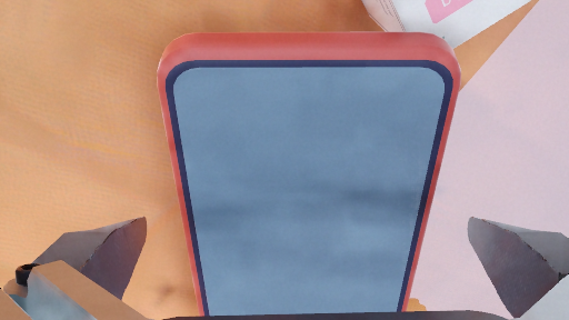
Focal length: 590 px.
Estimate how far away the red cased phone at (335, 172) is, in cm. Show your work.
Actual size ≈ 7.6 cm
Edge pixels: (173, 174), (439, 172)
Size in pixels = √((439 − 173)² + (174 − 172)²) = 266 px
Distance from the camera = focal length × actual size ÷ size in pixels = 590 × 7.6 ÷ 266 = 16.9 cm
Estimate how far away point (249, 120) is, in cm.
15.5
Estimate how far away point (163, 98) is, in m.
0.151
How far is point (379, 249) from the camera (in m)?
0.191
